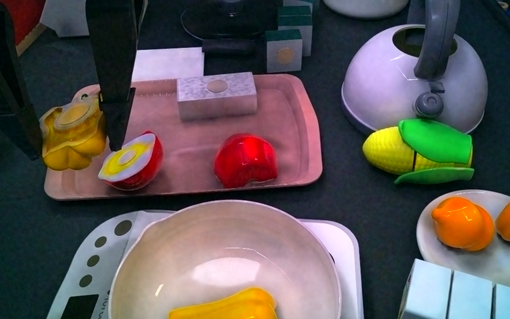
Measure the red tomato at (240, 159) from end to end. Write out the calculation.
True size ≈ 5.0 cm
Edge pixels: (213, 165), (275, 153)
Size in pixels = √((275 − 213)² + (165 − 153)²) = 63 px
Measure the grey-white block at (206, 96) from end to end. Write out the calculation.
True size ≈ 7.1 cm
Edge pixels: (176, 99), (256, 92)
Size in pixels = √((256 − 176)² + (99 − 92)²) = 80 px
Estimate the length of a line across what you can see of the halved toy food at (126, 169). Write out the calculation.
True size ≈ 4.9 cm
Edge pixels: (106, 183), (162, 147)
Size in pixels = √((162 − 106)² + (183 − 147)²) = 67 px
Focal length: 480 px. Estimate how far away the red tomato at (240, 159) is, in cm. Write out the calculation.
Depth = focal length × true size ÷ size in pixels = 480 × 5.0 ÷ 63 = 38.1 cm
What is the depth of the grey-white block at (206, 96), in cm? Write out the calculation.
Depth = focal length × true size ÷ size in pixels = 480 × 7.1 ÷ 80 = 42.6 cm
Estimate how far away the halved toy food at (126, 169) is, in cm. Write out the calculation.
Depth = focal length × true size ÷ size in pixels = 480 × 4.9 ÷ 67 = 35.1 cm
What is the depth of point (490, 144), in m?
0.408
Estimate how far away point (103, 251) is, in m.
0.304
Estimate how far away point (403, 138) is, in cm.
35.3
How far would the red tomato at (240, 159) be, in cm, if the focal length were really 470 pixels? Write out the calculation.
Depth = focal length × true size ÷ size in pixels = 470 × 5.0 ÷ 63 = 37.3 cm
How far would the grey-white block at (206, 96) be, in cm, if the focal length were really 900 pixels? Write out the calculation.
Depth = focal length × true size ÷ size in pixels = 900 × 7.1 ÷ 80 = 79.9 cm
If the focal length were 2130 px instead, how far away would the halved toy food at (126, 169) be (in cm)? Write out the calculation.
Depth = focal length × true size ÷ size in pixels = 2130 × 4.9 ÷ 67 = 155.8 cm
